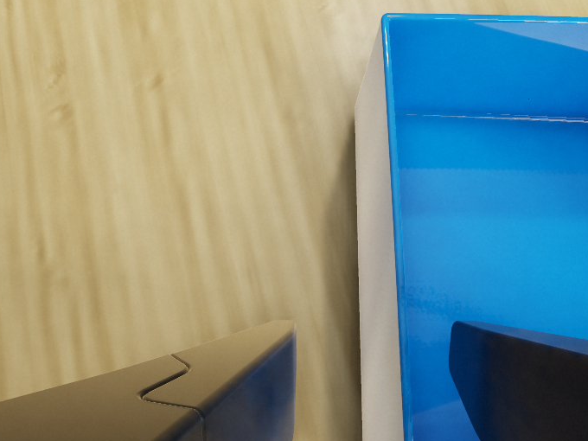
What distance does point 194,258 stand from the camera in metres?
0.120

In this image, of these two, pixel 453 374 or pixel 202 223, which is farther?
pixel 202 223

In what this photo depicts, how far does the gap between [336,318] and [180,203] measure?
0.055 meters

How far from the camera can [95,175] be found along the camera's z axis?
0.126m

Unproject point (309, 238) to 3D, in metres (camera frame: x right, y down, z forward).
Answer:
(0.005, 0.005, 0.121)

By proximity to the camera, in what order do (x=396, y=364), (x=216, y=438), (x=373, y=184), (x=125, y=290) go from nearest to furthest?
(x=216, y=438) → (x=396, y=364) → (x=373, y=184) → (x=125, y=290)

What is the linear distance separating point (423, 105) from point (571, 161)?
47 mm

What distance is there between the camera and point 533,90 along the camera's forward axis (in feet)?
0.364

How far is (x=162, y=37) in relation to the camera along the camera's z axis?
136mm

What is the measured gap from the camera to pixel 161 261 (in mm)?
120

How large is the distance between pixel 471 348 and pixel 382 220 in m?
0.029

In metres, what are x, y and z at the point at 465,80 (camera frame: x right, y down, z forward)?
(0.044, -0.036, 0.108)

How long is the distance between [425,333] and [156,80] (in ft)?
0.357

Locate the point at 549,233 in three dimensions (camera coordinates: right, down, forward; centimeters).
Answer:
(7.2, 0.4, 11.8)

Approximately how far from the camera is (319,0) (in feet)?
0.457

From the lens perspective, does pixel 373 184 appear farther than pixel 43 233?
No

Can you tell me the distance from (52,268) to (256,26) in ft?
0.312

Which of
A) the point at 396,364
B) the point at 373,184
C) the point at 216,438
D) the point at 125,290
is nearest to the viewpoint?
the point at 216,438

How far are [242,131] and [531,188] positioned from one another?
8.6 centimetres

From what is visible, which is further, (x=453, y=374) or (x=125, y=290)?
(x=125, y=290)

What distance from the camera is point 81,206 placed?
12.4 centimetres

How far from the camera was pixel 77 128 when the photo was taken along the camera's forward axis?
0.129m

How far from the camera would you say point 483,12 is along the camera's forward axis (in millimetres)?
138
